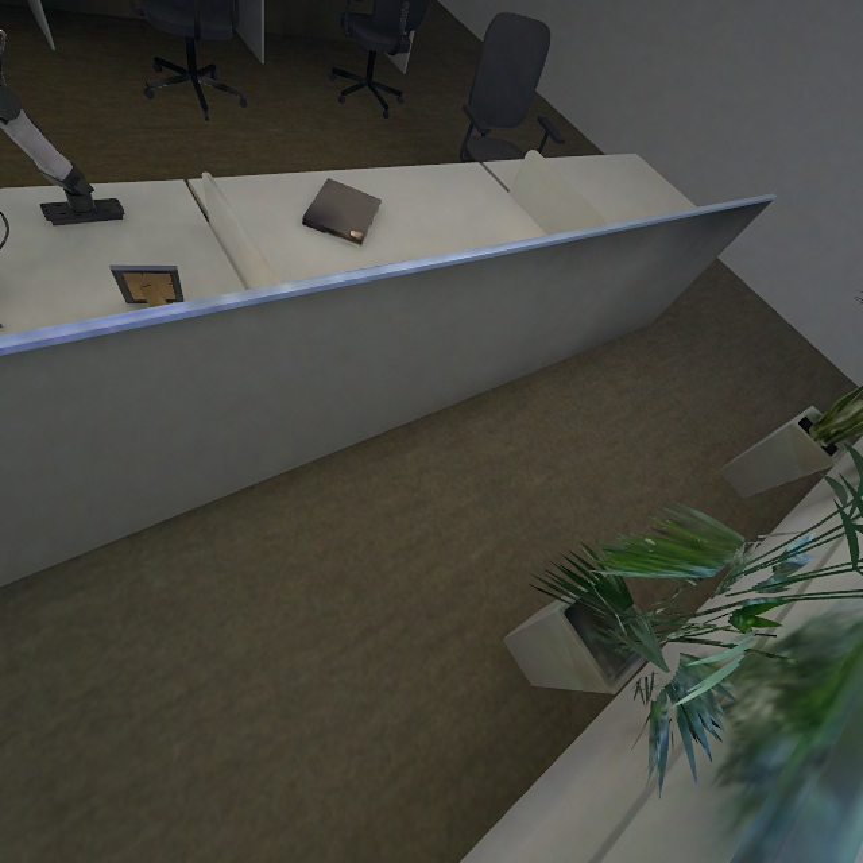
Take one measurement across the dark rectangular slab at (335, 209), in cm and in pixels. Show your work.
Real size: about 23.0 cm
Edges: (312, 200), (372, 224)
Size in pixels = sqrt((372 - 312)^2 + (224 - 200)^2) = 65 px
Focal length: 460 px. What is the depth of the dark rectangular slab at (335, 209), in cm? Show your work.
Depth = focal length * real size / size in pixels = 460 * 23.0 / 65 = 162.8 cm
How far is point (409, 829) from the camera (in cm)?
144.4
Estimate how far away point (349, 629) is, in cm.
169.6
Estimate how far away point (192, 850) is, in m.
1.279
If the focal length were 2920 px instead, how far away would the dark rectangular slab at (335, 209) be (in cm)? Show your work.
Depth = focal length * real size / size in pixels = 2920 * 23.0 / 65 = 1033.2 cm
